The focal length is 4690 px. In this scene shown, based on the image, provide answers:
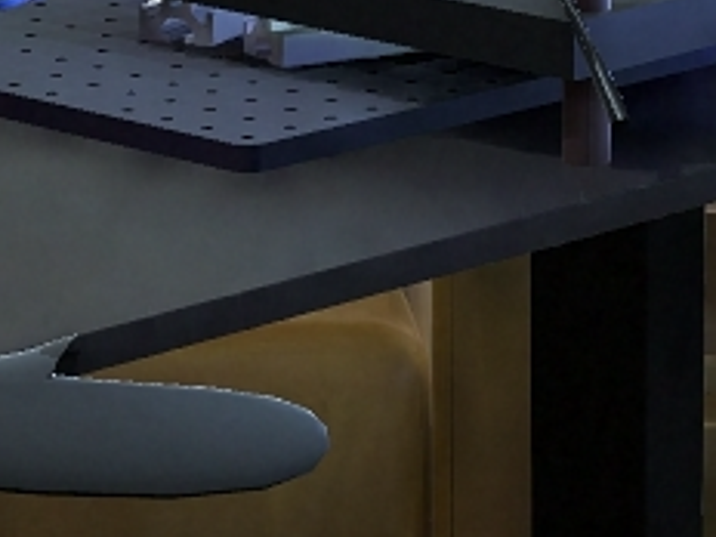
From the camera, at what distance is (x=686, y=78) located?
7.205ft

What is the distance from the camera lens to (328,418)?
281.3cm

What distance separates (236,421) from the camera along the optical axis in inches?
65.13

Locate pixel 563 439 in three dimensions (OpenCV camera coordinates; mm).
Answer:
(107, 89, 2443)

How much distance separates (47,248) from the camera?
190.2cm

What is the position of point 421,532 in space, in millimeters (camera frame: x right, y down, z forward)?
(38, 160, 2848)

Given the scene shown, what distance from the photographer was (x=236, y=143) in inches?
79.61

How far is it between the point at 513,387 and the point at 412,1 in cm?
77.5

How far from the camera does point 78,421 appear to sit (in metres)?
1.65

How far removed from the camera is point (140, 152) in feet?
6.76

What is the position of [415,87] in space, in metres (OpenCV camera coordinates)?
(0.026, -0.082, 2.124)

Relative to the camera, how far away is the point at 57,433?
164.2 centimetres

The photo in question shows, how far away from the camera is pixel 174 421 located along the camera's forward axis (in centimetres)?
165.3
